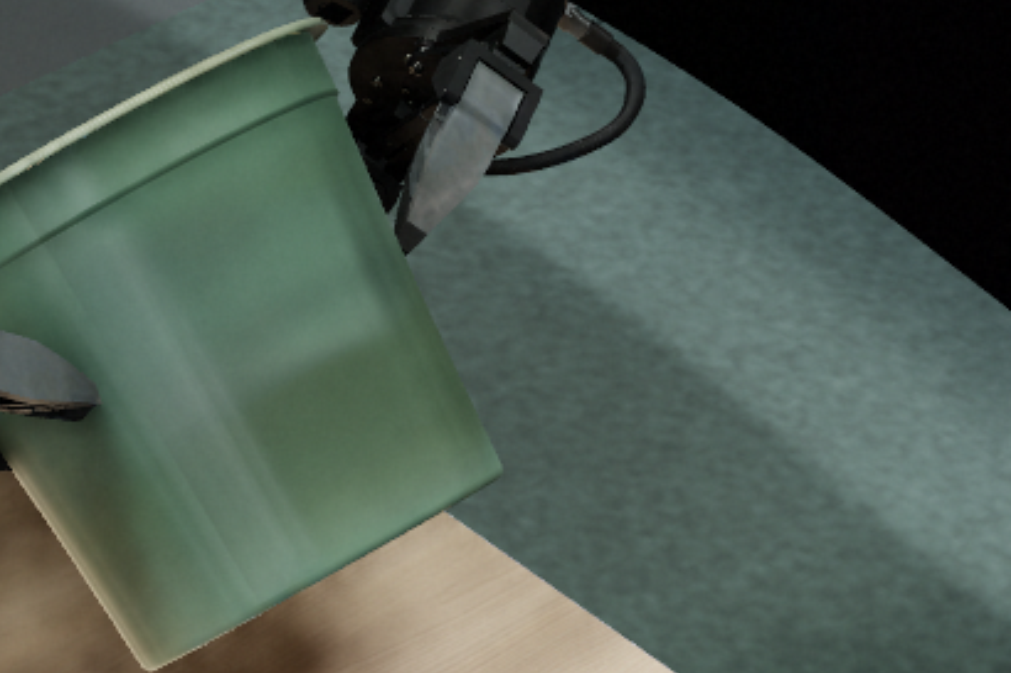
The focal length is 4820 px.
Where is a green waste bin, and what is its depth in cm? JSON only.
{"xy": [272, 449], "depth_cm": 186.7}
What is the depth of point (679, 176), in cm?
341.2
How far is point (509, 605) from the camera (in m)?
2.110
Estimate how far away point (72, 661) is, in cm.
206.5
